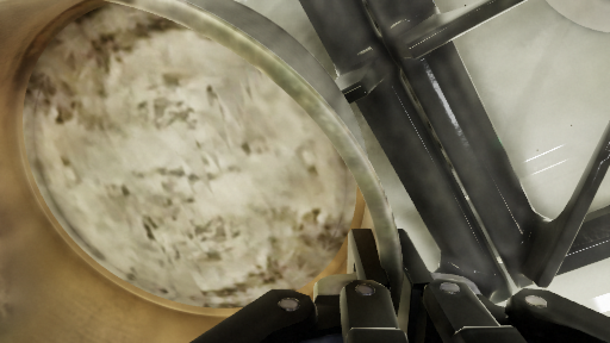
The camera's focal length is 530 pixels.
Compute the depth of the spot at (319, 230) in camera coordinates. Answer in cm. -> Roughly 20.3 centimeters.
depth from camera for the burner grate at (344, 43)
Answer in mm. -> Approximately 208 millimeters.
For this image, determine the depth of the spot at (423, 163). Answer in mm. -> Close to 224 millimeters.
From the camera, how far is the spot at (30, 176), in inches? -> Depth: 8.4 inches.
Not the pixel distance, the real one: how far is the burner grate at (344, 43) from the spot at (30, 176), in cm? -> They're about 13.7 centimeters apart.
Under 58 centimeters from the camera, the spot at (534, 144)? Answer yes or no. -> yes
